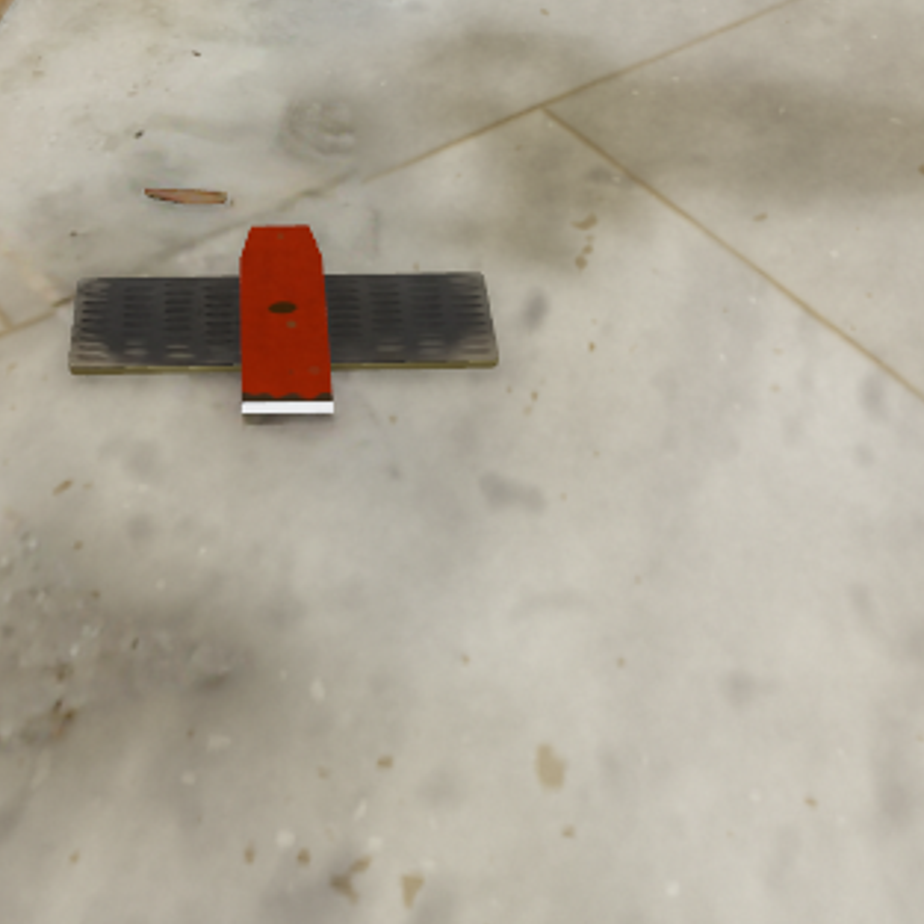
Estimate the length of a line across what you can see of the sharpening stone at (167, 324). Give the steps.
Actual size ≈ 6.7 cm
Opposite edges: (71, 327), (241, 323)
Size in the image = √((241 - 71)² + (327 - 323)²) = 170 px
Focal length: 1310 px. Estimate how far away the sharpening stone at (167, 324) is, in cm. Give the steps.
Distance = focal length × actual size / size in the image = 1310 × 6.7 / 170 = 51.6 cm
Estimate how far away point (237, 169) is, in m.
0.59
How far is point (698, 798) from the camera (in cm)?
39.2
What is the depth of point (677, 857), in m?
0.38
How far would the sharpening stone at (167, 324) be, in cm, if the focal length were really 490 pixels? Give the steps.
Distance = focal length × actual size / size in the image = 490 × 6.7 / 170 = 19.3 cm
